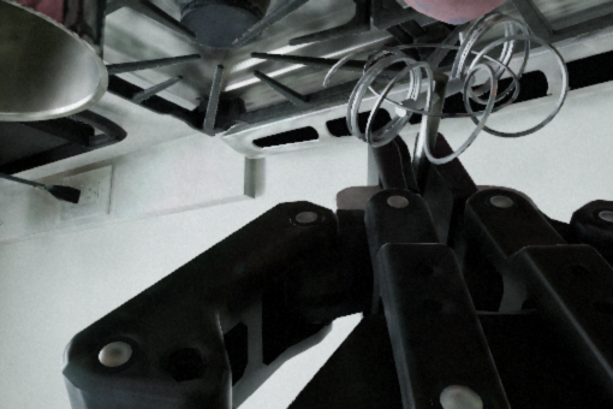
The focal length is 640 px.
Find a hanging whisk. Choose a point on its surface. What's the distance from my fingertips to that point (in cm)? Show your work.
Where the fingertips would meet: pixel (399, 169), depth: about 16.9 cm
Hanging whisk: pixel (459, 82), depth: about 14.0 cm
Ahead = object depth - fingertip depth = 14.0 - 16.9 = -2.9 cm
Right of the fingertips: about 0.6 cm
Down from the fingertips: about -1.7 cm
Total distance = sqrt(ahead^2 + right^2 + down^2) = sqrt((-2.9)^2 + 0.6^2 + (-1.7)^2) = 3.4 cm
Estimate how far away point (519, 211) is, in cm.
12.0
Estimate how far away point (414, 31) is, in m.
0.58
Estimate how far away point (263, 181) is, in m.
0.82
